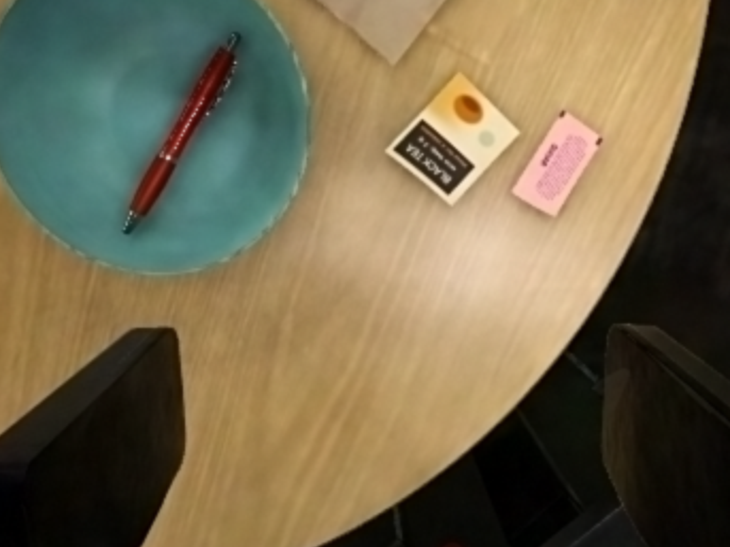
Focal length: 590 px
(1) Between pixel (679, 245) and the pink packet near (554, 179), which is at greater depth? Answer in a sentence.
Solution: The farther one is pixel (679, 245).
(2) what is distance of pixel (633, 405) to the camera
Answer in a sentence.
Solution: Its depth is about 7.4 centimeters.
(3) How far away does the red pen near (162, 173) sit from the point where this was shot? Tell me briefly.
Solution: Estimated at 35.9 centimeters.
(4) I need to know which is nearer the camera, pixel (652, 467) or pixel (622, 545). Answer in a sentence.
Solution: I'd say pixel (652, 467).
